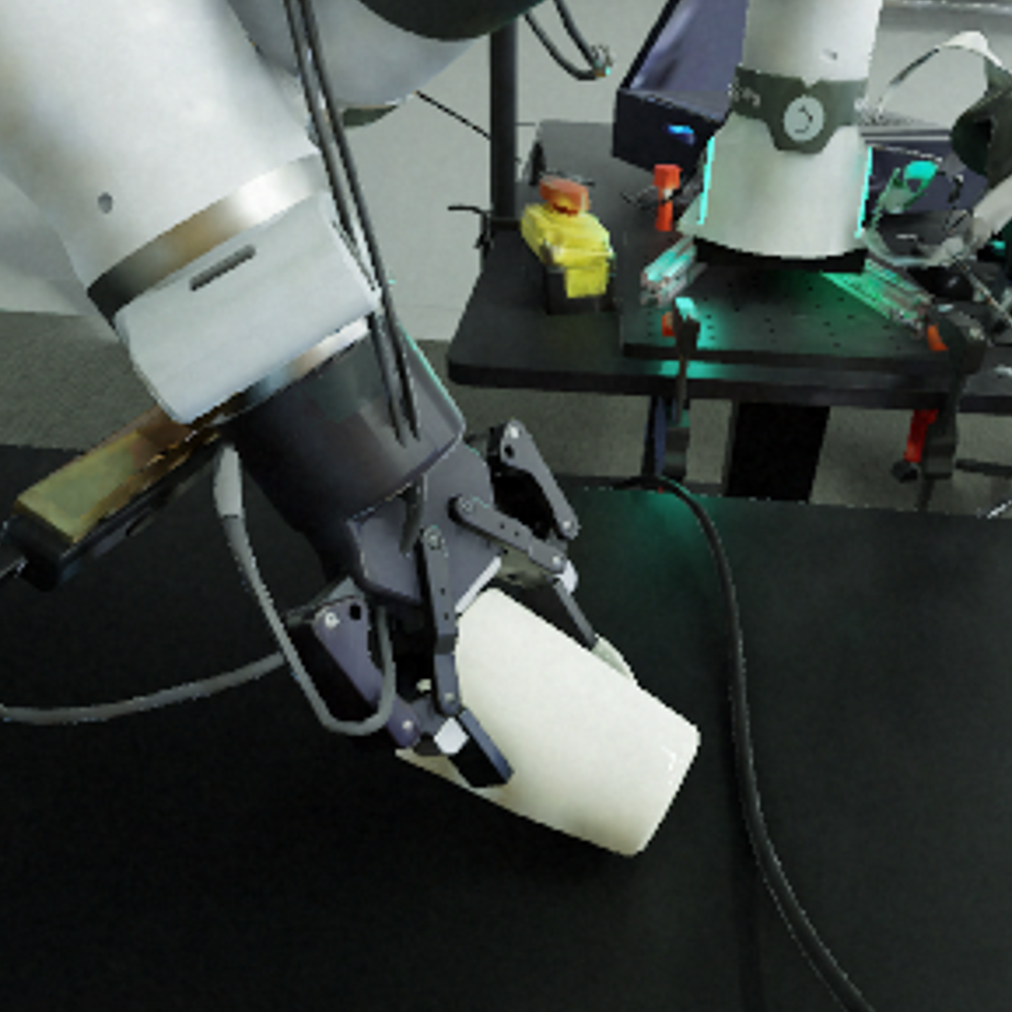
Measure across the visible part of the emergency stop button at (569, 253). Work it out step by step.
Physical span ≈ 11.7 cm
Edges: (569, 179), (569, 314)
Span in the image = 314 − 179 = 135 px
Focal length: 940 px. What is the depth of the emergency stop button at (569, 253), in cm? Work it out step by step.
Depth = focal length × physical span / span in the image = 940 × 11.7 / 135 = 81.5 cm
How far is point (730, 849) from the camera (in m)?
0.421
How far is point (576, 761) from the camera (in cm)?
36.6
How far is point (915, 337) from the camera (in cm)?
82.2
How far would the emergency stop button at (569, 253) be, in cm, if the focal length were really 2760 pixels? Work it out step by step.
Depth = focal length × physical span / span in the image = 2760 × 11.7 / 135 = 239.2 cm
